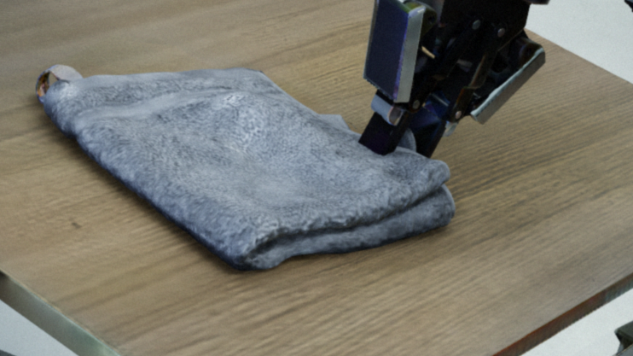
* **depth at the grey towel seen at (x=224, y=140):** 1003 mm
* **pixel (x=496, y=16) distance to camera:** 1030 mm
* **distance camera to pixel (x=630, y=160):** 1207 mm
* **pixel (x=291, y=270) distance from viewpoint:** 944 mm
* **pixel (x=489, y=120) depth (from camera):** 1199 mm
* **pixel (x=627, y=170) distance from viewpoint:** 1190 mm
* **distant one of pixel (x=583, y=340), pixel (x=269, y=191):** pixel (x=583, y=340)
